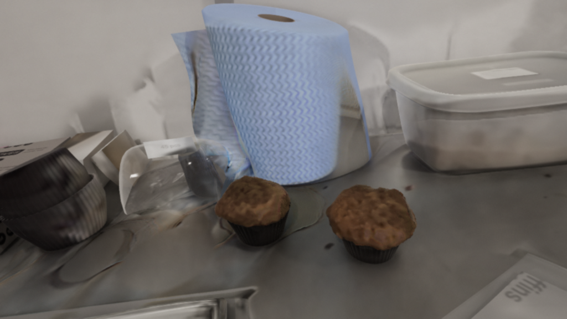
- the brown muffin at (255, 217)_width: 0.072 m
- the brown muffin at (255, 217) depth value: 0.299 m
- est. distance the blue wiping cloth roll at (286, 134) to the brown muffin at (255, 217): 0.139 m
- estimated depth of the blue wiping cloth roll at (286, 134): 0.404 m
